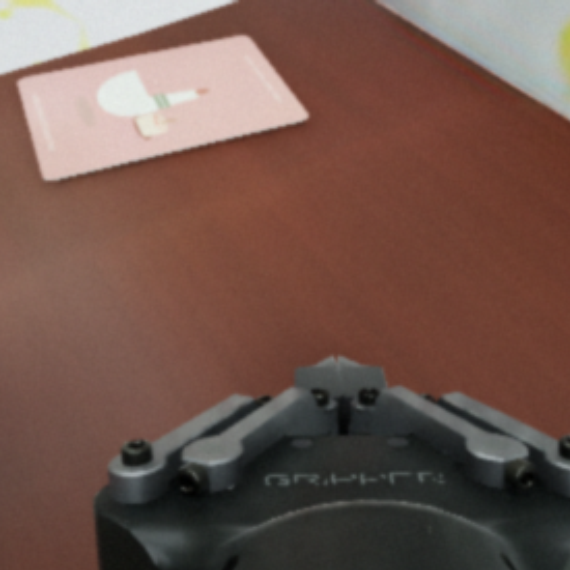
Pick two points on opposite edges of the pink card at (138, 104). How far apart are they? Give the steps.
Physical size ≈ 13.2 cm
Endpoints: (31, 130), (275, 72)
Size in pixels = sqrt((275 - 31)^2 + (130 - 72)^2) = 251 px
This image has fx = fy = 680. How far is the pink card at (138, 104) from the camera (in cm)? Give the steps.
Depth = focal length * physical size / size in pixels = 680 * 13.2 / 251 = 35.8 cm
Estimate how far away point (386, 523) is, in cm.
8.7
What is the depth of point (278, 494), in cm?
11.9
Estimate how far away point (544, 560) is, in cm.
10.6
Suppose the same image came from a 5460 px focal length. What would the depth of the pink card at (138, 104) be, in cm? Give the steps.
Depth = focal length * physical size / size in pixels = 5460 * 13.2 / 251 = 287.1 cm
